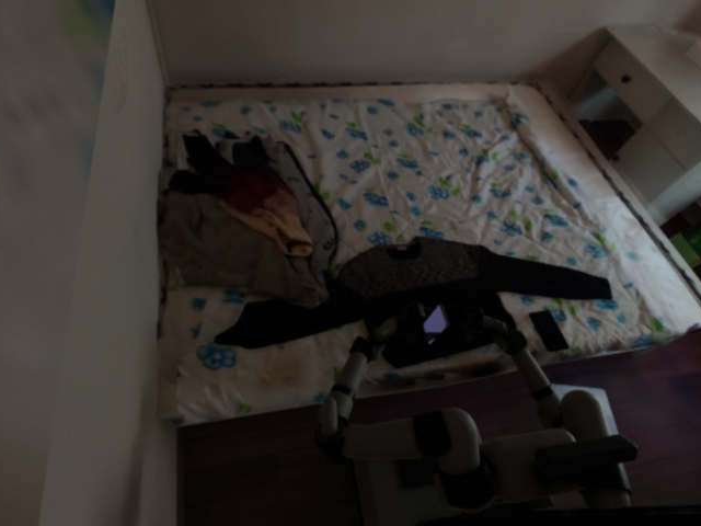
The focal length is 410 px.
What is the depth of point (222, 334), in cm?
129.5
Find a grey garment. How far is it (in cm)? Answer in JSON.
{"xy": [317, 284], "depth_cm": 138.9}
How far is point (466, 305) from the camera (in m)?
1.463
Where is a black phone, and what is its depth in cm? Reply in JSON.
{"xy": [553, 332], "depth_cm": 143.4}
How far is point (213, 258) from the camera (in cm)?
138.8
